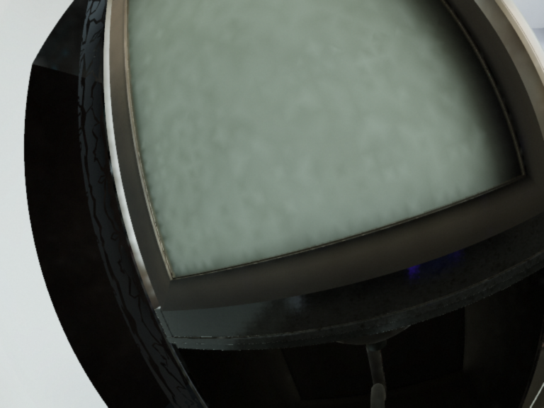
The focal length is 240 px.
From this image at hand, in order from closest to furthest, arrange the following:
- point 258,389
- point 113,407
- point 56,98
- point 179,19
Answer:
point 179,19 → point 258,389 → point 113,407 → point 56,98

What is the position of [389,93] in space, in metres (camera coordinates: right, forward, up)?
(0.179, 0.314, 0.169)

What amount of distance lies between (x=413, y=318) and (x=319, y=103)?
0.381 m

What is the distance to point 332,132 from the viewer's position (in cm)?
34.7

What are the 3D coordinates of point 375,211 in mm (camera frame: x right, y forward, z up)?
(154, 337, -11)

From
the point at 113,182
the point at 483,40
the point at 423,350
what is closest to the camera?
the point at 483,40

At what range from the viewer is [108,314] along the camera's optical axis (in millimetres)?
1105

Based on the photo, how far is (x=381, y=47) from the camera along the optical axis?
30.7 cm

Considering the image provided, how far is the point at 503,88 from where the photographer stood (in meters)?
0.233

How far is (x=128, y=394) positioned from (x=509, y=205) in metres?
1.826

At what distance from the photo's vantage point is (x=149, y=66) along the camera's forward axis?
0.454 m

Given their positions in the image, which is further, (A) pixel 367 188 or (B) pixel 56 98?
(B) pixel 56 98

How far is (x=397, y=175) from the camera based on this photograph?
322mm

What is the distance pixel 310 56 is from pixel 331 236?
11.63 inches

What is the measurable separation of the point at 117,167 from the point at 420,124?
652 mm

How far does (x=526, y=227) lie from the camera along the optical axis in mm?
245

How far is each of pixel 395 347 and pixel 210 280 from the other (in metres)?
0.876

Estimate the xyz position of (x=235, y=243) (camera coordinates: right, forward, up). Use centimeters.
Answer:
(-6.3, 41.3, -6.8)

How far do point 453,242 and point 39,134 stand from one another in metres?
1.834

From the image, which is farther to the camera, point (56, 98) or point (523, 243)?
point (56, 98)

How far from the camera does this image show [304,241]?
37.5cm

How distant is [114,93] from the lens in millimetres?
484

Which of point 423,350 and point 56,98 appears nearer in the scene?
point 423,350
